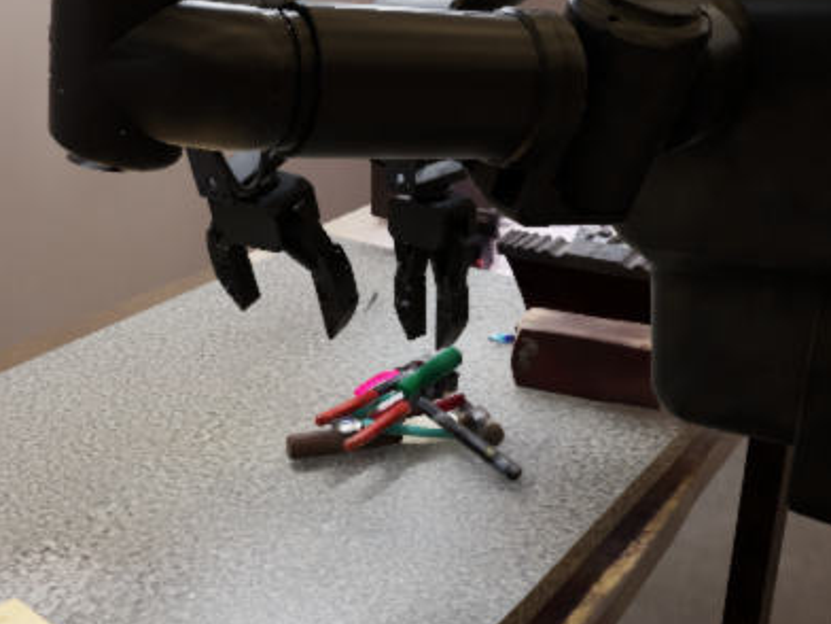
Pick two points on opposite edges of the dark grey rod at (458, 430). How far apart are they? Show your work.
Real span ≈ 14.2 cm
Edges: (418, 401), (520, 477)
Span in pixels = √((520 − 418)² + (477 − 401)²) = 127 px
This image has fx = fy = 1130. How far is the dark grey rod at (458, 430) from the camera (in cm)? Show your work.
Distance = focal length × real span ÷ span in pixels = 1130 × 14.2 ÷ 127 = 126.3 cm
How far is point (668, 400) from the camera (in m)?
0.895
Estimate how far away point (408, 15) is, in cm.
61.2
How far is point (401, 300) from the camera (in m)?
1.263
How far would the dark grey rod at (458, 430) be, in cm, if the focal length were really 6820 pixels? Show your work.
Distance = focal length × real span ÷ span in pixels = 6820 × 14.2 ÷ 127 = 762.6 cm
